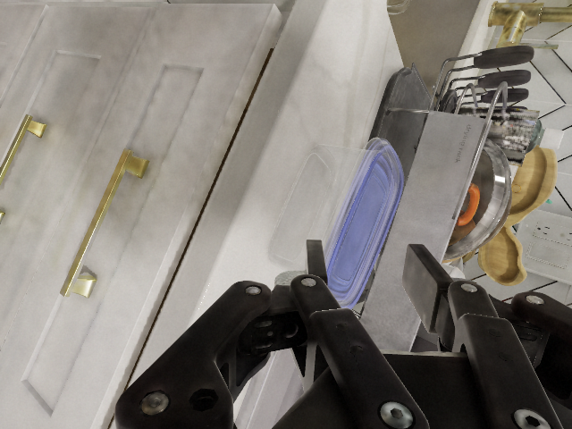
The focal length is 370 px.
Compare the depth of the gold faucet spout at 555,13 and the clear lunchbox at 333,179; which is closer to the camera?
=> the clear lunchbox
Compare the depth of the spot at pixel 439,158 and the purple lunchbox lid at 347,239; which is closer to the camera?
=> the purple lunchbox lid at 347,239
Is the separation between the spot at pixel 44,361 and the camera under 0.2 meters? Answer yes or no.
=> no
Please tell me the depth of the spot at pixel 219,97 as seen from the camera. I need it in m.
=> 0.351 meters
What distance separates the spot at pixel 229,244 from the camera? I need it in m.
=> 0.297 meters
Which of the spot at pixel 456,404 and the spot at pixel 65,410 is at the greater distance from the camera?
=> the spot at pixel 65,410
